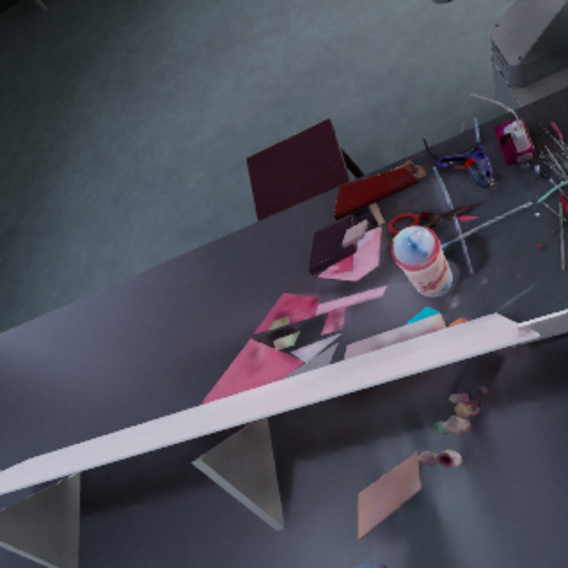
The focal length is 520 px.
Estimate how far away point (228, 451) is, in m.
0.968
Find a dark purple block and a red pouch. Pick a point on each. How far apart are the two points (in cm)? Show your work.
Dark purple block: at (341, 240), depth ~ 124.5 cm
Red pouch: at (345, 205), depth ~ 129.5 cm
Difference in the image plane ~ 9.4 cm
Depth difference = 129.5 - 124.5 = 5.0 cm
Straight-line distance = sqrt(difference in the image plane**2 + depth difference**2) = sqrt(9.4**2 + 5.0**2) = 10.6 cm
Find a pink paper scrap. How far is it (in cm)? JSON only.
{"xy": [293, 307], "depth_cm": 126.4}
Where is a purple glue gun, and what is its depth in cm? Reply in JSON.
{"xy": [474, 160], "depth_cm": 118.7}
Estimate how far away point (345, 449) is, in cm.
107.9
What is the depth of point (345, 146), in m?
2.342
